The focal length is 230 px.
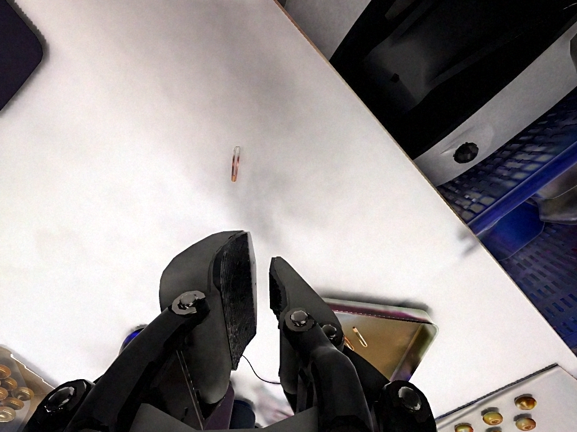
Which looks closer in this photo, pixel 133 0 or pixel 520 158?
pixel 133 0

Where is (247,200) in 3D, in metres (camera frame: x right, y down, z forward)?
(-0.028, -0.011, 0.154)

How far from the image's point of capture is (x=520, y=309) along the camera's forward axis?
0.638 feet

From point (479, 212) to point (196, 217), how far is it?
25.56 inches

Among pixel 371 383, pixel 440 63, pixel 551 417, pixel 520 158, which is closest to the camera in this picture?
pixel 371 383

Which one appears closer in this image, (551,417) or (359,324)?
(359,324)

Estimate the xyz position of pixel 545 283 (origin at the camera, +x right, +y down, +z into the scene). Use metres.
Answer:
(0.878, 0.230, 0.768)

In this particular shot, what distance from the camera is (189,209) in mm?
157

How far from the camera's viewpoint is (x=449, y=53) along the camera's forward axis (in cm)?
48.5

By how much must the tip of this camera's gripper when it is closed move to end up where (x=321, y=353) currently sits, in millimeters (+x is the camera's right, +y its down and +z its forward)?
(20, 7, -69)

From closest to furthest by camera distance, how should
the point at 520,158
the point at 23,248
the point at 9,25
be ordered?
the point at 9,25 → the point at 23,248 → the point at 520,158

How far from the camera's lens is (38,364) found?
9.03 inches

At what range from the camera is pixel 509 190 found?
0.515m

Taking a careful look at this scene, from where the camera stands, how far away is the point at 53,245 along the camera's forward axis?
170mm

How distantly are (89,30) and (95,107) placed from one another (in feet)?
0.122

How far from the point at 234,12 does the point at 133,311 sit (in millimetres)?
232

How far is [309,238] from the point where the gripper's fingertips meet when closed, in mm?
53

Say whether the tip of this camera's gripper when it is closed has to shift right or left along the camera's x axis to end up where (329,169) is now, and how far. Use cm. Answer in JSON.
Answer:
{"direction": "right", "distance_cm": 3.9}

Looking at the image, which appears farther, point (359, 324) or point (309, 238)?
point (359, 324)

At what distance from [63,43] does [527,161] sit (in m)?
0.962

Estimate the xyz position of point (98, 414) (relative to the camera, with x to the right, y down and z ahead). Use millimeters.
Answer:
(-33, 35, 39)

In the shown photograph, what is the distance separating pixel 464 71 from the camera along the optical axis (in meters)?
0.570

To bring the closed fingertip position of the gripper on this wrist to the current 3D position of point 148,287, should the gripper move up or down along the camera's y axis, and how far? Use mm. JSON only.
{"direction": "down", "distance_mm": 34}

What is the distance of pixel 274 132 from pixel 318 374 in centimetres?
12.2

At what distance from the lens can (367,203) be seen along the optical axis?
15.5 cm

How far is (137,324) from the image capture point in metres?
0.204

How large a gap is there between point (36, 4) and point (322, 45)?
452mm
